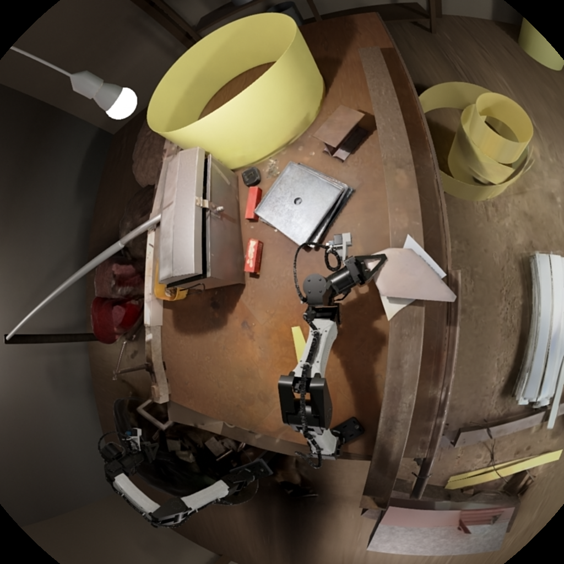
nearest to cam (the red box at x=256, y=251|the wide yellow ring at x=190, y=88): The red box.
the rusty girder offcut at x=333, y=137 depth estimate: 0.69 m.
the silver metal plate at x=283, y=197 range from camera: 0.82 m.
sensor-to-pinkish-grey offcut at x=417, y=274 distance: 0.54 m.
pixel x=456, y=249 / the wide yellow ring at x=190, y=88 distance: 1.73 m.
